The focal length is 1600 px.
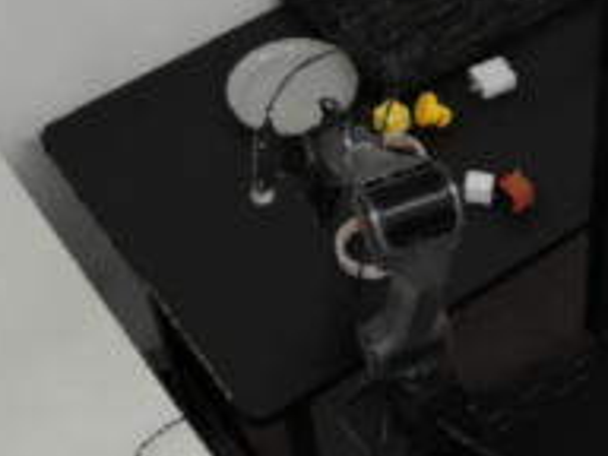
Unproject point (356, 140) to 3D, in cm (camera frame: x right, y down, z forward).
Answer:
(5.5, -9.2, 169.4)

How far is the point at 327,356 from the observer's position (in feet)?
6.615

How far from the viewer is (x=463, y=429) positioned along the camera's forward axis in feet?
6.239

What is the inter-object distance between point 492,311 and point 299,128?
805 mm

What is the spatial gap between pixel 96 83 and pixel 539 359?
97.9cm

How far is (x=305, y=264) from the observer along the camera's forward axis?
2.107 metres

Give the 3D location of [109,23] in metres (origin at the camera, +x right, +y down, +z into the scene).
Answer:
(-0.276, -0.290, 2.280)

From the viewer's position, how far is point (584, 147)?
2.180 m

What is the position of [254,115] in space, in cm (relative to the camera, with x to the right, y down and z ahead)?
(-6.9, -15.9, 227.0)

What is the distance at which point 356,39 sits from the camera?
2.334 meters

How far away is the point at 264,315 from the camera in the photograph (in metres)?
2.065

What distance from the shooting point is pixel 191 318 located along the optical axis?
207.4cm

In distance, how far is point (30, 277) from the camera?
6.932 feet

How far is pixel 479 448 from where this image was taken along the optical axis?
6.062 ft
